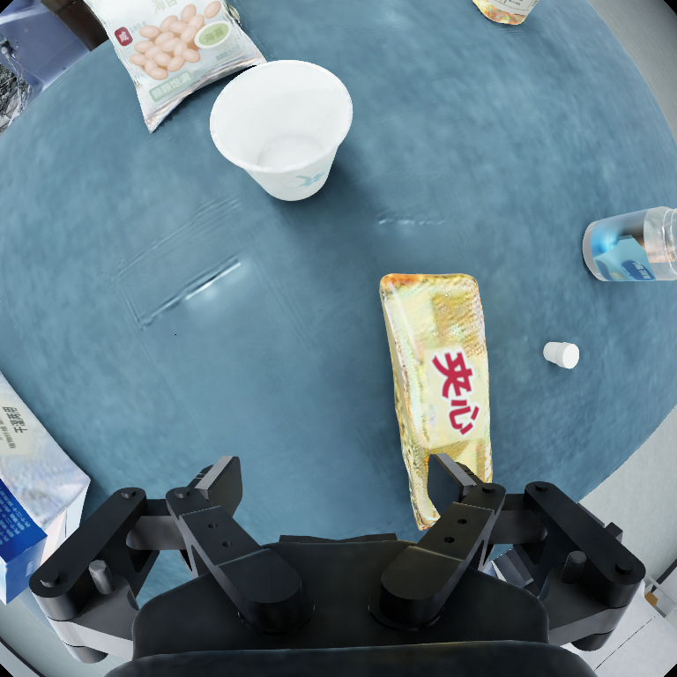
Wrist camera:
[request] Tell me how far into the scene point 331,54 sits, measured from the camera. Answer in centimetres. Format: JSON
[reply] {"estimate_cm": 20.4}
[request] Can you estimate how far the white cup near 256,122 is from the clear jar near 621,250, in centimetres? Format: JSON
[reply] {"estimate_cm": 28.9}
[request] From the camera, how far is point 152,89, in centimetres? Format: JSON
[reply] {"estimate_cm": 17.3}
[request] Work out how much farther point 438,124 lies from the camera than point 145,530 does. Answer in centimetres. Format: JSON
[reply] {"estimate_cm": 13.9}
